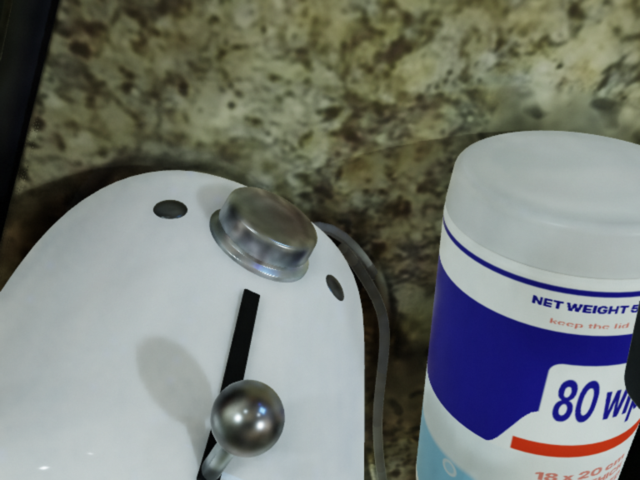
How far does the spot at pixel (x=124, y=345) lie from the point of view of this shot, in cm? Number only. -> 18.3
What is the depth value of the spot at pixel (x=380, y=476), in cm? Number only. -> 39.0
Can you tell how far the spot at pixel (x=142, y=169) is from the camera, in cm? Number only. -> 30.6
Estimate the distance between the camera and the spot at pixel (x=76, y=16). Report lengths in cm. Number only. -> 26.8
